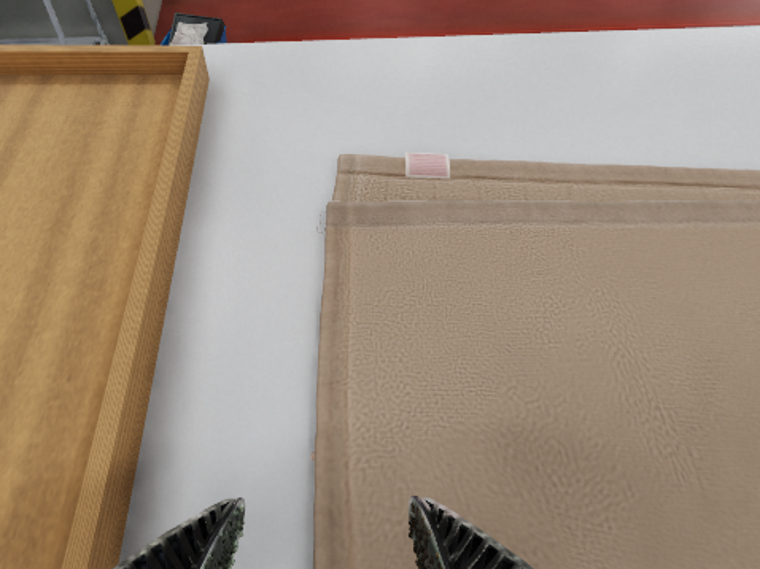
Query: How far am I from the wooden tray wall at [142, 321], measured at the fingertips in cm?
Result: 11.7
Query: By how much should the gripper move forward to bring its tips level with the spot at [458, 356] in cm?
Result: 9.1
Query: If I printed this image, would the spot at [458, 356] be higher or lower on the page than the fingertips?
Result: higher
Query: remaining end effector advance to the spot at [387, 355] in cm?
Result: 9.1
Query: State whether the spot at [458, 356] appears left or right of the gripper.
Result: right
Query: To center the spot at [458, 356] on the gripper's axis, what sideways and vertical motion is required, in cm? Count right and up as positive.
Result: 5.9, -1.1
